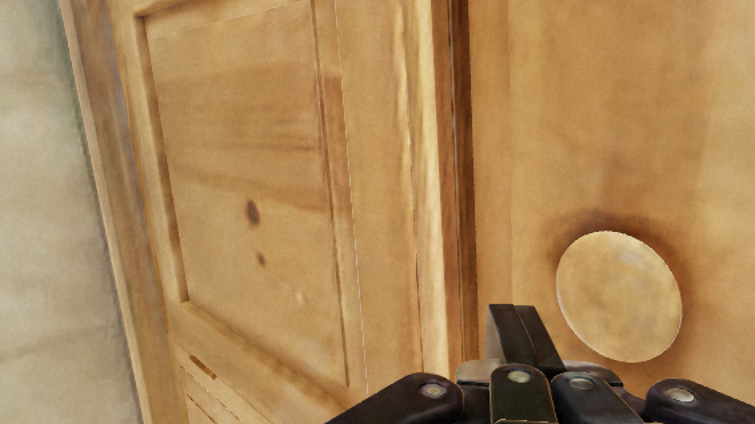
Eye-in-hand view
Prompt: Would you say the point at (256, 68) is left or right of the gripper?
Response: left

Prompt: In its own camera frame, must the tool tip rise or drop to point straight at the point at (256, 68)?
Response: up

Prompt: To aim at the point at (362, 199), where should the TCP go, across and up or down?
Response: 5.4 cm to the left / 0.7 cm up

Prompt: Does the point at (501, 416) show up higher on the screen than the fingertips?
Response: no

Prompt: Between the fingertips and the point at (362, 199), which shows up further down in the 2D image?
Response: the fingertips

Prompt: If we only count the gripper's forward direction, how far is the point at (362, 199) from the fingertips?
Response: ~15.2 cm

